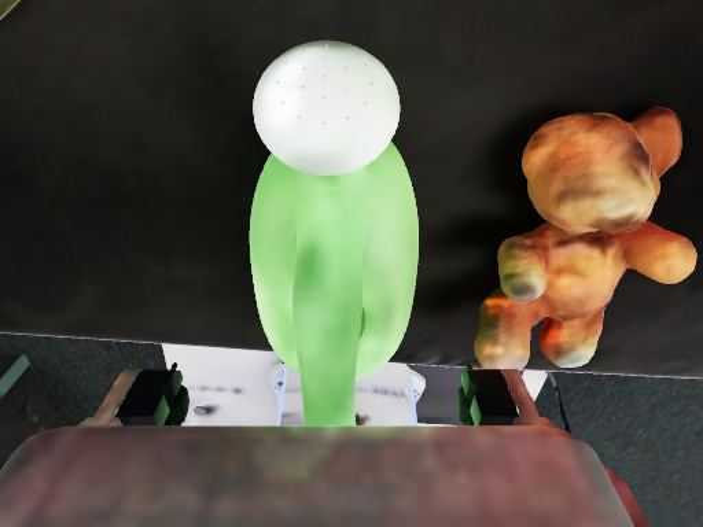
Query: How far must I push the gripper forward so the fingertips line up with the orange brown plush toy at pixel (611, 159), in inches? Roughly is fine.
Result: 3 inches along the approach axis.
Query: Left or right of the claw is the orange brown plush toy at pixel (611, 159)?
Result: Right, that's it.
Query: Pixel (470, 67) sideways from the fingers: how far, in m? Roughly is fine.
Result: Probably 0.06 meters to the right.
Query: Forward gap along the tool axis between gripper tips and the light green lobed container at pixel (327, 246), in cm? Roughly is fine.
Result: 2 centimeters more.
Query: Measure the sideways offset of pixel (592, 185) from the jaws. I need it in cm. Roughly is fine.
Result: Should be 11 centimeters to the right.
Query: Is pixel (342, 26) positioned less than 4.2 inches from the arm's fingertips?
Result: no
